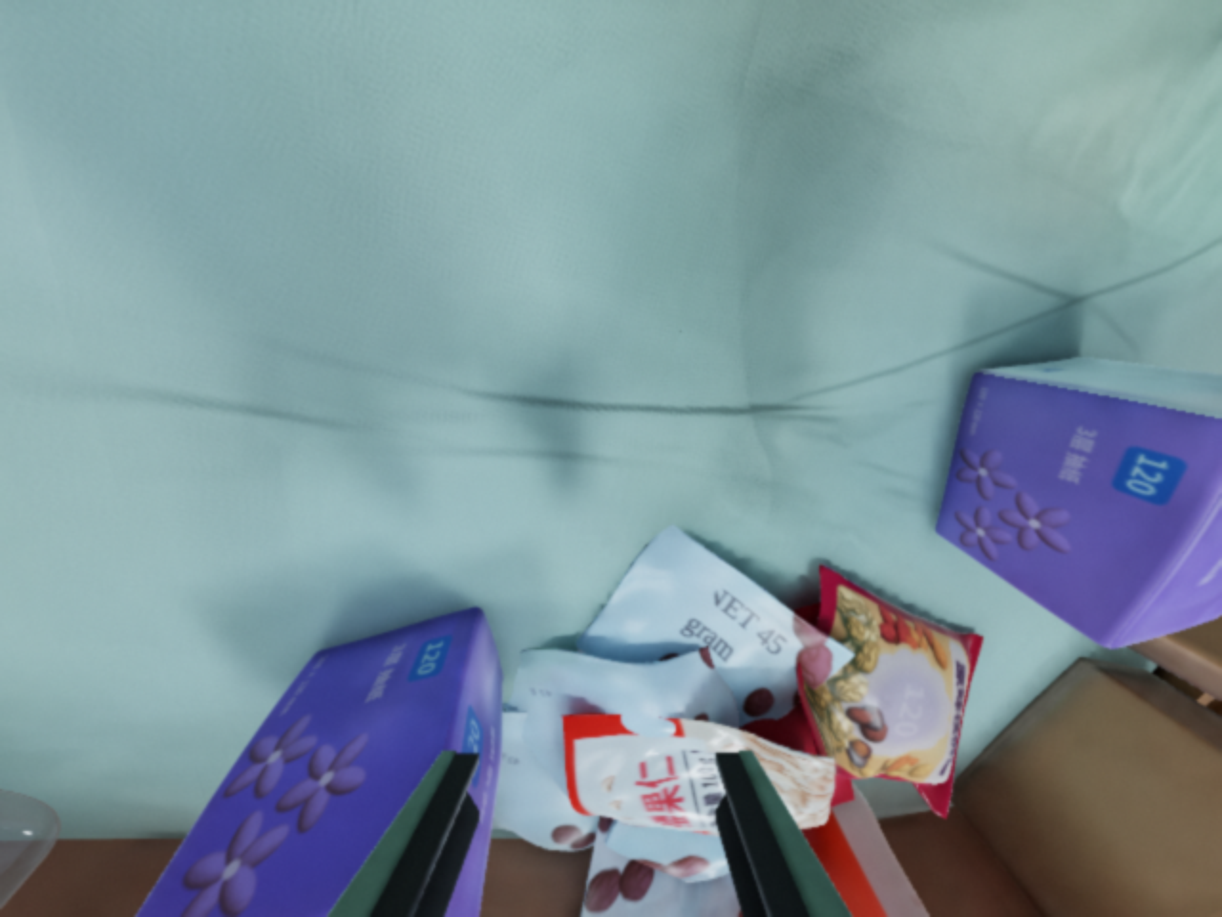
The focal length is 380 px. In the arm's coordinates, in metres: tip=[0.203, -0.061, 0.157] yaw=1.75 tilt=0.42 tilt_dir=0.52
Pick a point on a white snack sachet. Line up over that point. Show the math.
White snack sachet: at (652, 618)
Spot straight below the gripper: (576, 558)
Gap right in the picture ≈ 0.045 m
Gap up in the picture ≈ -0.041 m
Picture right, in the arm's axes = (cos(yaw), sin(yaw)) = (cos(1.75), sin(1.75)) = (-0.178, 0.984)
Picture up, in the arm's axes = (-sin(yaw), cos(yaw)) = (-0.984, -0.178)
Move = gap right × picture right + gap up × picture up = 0.045 × (-0.178, 0.984) + (-0.041) × (-0.984, -0.178) = (0.032, 0.052) m
Goal = tip + move = (0.203, -0.061) + (0.032, 0.052) = (0.235, -0.009) m
Distance to move = √(0.032² + 0.052²) = 0.061 m
Lined up to begin with (within 0.02 m)? 0.061 ≥ 0.02, so no
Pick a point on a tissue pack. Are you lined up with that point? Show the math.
Tissue pack: at (1129, 488)
Spot straight below the gripper: (576, 558)
Gap right in the picture ≈ 0.241 m
Gap up in the picture ≈ 0.069 m
Picture right, in the arm's axes = (cos(yaw), sin(yaw)) = (cos(1.75), sin(1.75)) = (-0.178, 0.984)
Picture up, in the arm's axes = (-sin(yaw), cos(yaw)) = (-0.984, -0.178)
Move = gap right × picture right + gap up × picture up = 0.241 × (-0.178, 0.984) + 0.069 × (-0.984, -0.178) = (-0.111, 0.225) m
Goal = tip + move = (0.203, -0.061) + (-0.111, 0.225) = (0.092, 0.164) m
Distance to move = √((-0.111)² + 0.225²) = 0.251 m
Lined up (within 0.02 m)? 0.251 ≥ 0.02, so no
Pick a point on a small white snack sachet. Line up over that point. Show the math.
Small white snack sachet: at (564, 671)
Spot straight below the gripper: (576, 558)
Gap right in the picture ≈ -0.012 m
Gap up in the picture ≈ -0.081 m
Picture right, in the arm's axes = (cos(yaw), sin(yaw)) = (cos(1.75), sin(1.75)) = (-0.178, 0.984)
Picture up, in the arm's axes = (-sin(yaw), cos(yaw)) = (-0.984, -0.178)
Move = gap right × picture right + gap up × picture up = -0.012 × (-0.178, 0.984) + (-0.081) × (-0.984, -0.178) = (0.082, 0.003) m
Goal = tip + move = (0.203, -0.061) + (0.082, 0.003) = (0.285, -0.058) m
Distance to move = √(0.082² + 0.003²) = 0.082 m
Lined up to begin with (within 0.02 m)? 0.082 ≥ 0.02, so no
